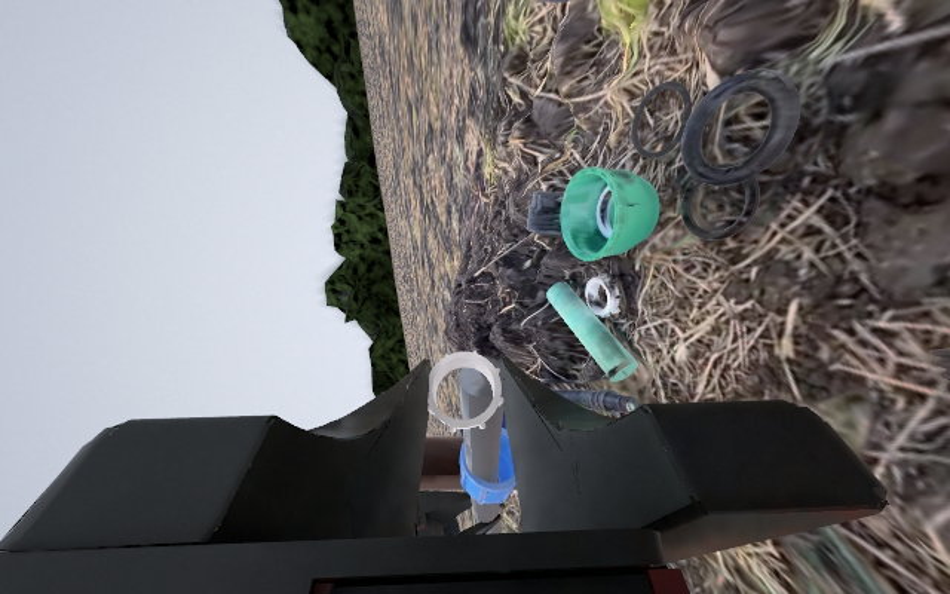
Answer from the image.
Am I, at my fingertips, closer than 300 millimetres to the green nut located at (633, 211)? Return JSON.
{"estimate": true}
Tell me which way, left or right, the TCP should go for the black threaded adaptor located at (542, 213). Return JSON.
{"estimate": "right"}
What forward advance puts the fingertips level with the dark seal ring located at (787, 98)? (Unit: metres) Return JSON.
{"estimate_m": 0.070}
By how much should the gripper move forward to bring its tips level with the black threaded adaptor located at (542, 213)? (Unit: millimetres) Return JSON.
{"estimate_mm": 163}
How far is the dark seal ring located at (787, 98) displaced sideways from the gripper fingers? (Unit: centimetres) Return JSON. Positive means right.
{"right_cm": 14.6}
